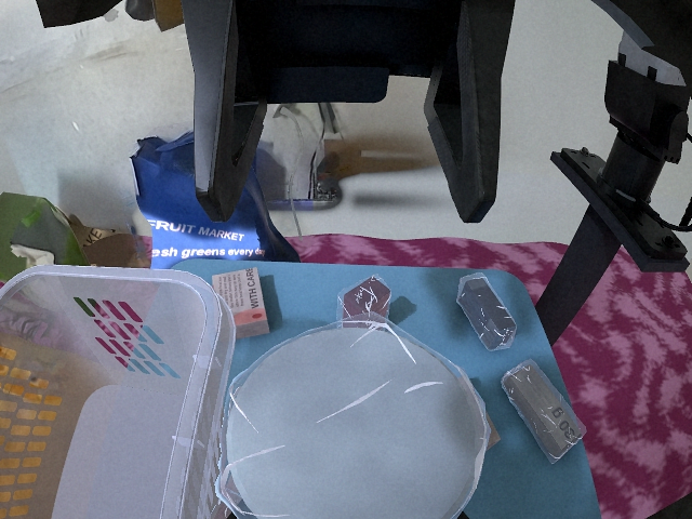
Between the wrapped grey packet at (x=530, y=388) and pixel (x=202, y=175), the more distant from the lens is the wrapped grey packet at (x=530, y=388).
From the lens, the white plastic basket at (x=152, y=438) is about 22.4 centimeters away.
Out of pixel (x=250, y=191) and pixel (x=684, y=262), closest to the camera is pixel (x=684, y=262).
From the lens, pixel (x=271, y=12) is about 10.2 centimeters away.
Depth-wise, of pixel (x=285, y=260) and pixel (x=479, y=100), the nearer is pixel (x=479, y=100).
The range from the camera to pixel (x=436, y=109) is 11.9 centimeters.
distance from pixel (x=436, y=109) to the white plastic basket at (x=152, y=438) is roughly 29.5 centimeters
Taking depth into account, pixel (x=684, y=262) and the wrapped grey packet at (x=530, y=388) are 21.2 centimeters apart.
